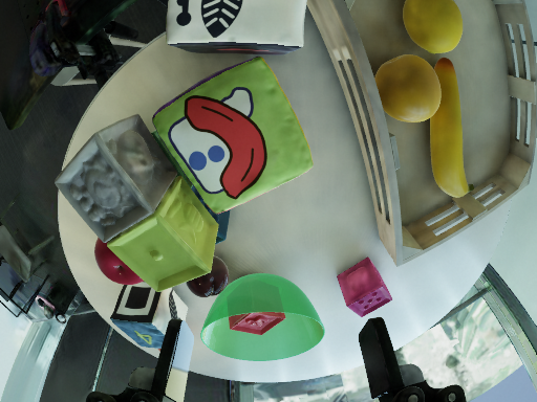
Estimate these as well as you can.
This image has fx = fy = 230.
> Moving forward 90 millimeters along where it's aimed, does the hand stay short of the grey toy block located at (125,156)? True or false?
false
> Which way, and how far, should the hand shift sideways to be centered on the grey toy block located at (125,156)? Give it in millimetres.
86 millimeters to the left
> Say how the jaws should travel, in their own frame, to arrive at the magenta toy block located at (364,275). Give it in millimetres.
125 millimeters to the right, 129 millimeters down, 125 millimeters forward
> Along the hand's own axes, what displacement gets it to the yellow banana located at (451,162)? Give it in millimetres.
186 millimeters to the right, 42 millimeters up, 116 millimeters forward
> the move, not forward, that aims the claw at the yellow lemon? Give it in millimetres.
135 millimeters to the right, 167 millimeters up
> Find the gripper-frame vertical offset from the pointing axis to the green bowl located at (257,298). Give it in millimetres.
99 millimeters down
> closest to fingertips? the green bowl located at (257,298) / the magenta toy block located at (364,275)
the green bowl
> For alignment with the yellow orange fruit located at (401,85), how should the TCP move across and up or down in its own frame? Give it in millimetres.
96 millimeters to the right, 106 millimeters up
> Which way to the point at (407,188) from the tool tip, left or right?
right
